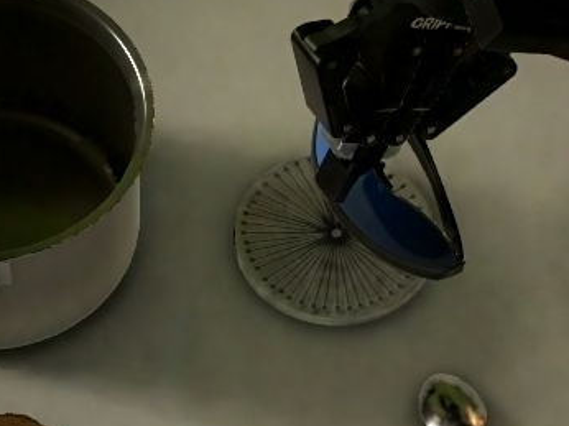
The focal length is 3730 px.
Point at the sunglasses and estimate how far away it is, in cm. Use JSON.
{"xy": [405, 227], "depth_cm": 182.5}
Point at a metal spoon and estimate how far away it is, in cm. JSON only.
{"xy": [444, 392], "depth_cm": 187.1}
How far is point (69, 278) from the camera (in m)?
1.846
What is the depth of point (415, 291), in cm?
191.0
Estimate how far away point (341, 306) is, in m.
1.899
